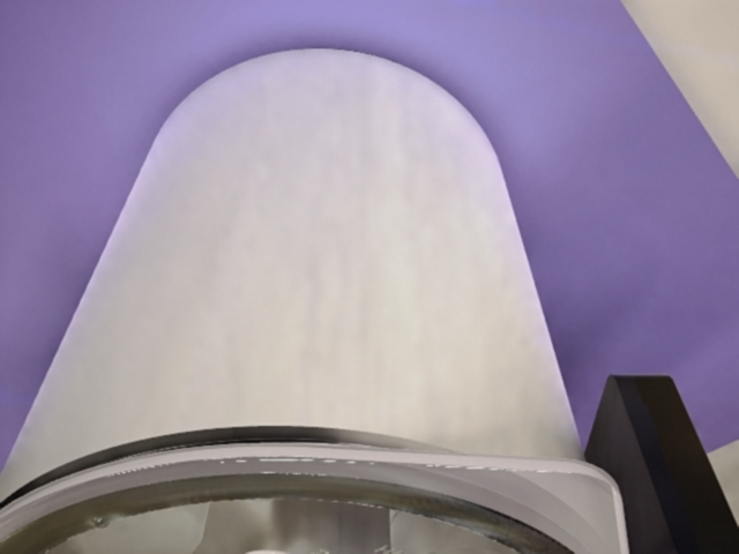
How far from the spot at pixel (125, 47) is the spot at pixel (536, 172)? Use millimetres. 92
What distance is the spot at pixel (514, 223) from the camera at? Use millimetres. 134
How far away from the viewer does the spot at pixel (237, 186) sit? Use millimetres. 105
Depth comparison between the spot at pixel (726, 436) and the spot at pixel (646, 152): which is farther? spot at pixel (726, 436)
